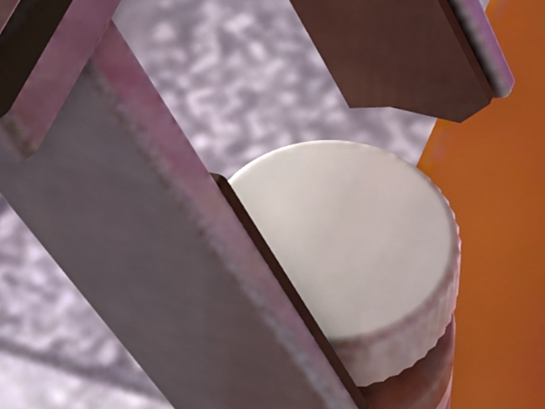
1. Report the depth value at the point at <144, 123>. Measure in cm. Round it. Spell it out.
Twenty-seven centimetres.
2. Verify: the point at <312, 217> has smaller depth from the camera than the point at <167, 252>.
No.
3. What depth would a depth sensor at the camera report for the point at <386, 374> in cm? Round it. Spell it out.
Thirty-two centimetres.
